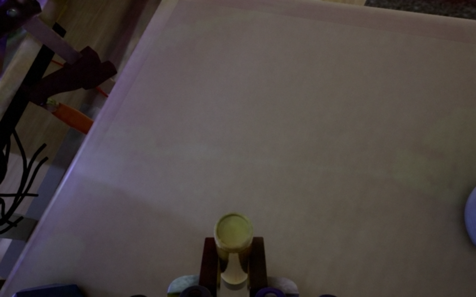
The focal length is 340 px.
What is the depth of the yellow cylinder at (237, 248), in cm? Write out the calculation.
Actual size ~ 1.5 cm
Edges: (216, 248), (251, 248)
Size in the image = 251 - 216 = 35 px
Distance from the camera = focal length * actual size / size in the image = 340 * 1.5 / 35 = 14.6 cm
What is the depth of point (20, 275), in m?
0.320
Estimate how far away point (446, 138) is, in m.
0.255
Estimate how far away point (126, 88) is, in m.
0.363
